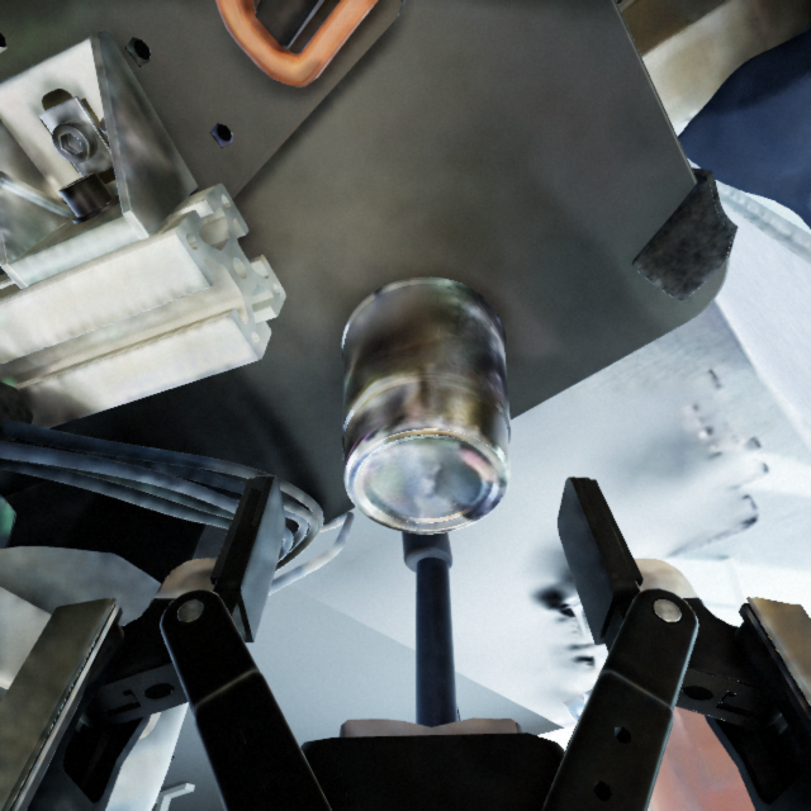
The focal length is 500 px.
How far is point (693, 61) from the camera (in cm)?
47.6
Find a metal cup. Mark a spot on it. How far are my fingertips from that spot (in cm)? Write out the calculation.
Where the fingertips would meet: pixel (419, 473), depth: about 15.2 cm
Metal cup: pixel (431, 451), depth: about 14.0 cm
Ahead = object depth - fingertip depth = 14.0 - 15.2 = -1.2 cm
Right of the fingertips: about 0.3 cm
Down from the fingertips: about -0.7 cm
Distance = sqrt(ahead^2 + right^2 + down^2) = sqrt((-1.2)^2 + 0.3^2 + (-0.7)^2) = 1.4 cm
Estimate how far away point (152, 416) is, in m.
0.224
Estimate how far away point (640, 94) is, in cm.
14.5
